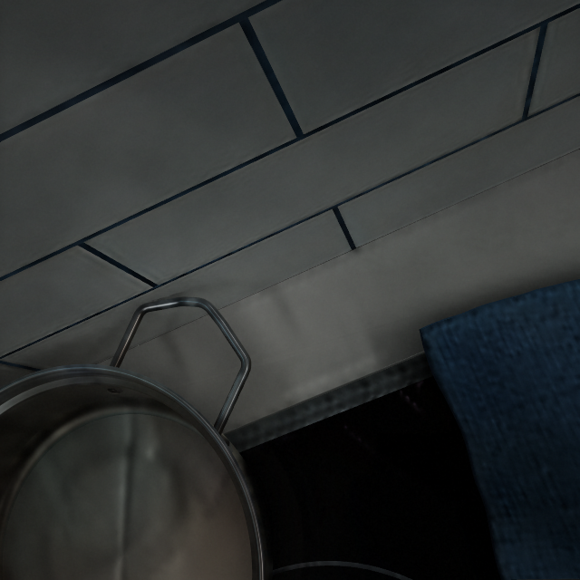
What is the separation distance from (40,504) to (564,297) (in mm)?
159

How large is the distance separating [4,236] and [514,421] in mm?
124

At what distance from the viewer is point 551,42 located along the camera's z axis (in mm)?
129

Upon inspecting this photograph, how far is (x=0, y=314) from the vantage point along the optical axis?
0.498 ft

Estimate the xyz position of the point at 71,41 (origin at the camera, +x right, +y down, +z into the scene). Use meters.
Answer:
(-0.028, -0.032, 0.086)

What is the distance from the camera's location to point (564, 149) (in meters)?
0.185

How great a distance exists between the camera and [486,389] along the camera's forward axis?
0.546ft

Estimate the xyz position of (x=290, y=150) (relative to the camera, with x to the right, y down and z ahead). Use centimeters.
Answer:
(0.0, -2.8, 13.1)

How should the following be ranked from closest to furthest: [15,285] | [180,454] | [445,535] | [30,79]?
[30,79]
[15,285]
[445,535]
[180,454]

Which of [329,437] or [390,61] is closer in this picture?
[390,61]

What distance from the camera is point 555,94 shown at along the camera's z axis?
0.496 ft

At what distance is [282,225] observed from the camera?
16.3cm

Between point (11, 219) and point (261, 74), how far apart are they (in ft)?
0.170

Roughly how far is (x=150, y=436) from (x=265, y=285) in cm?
5.5

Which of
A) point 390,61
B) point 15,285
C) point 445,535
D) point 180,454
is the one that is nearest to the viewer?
point 390,61

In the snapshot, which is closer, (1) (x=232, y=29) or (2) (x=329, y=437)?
(1) (x=232, y=29)

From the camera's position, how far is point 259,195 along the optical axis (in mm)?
144

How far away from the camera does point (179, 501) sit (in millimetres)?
186

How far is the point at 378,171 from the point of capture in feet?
0.507

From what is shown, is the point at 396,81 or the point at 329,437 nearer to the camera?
the point at 396,81

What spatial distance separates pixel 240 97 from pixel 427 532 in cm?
12.0

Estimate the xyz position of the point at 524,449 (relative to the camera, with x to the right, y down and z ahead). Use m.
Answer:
(0.058, 0.039, 0.163)
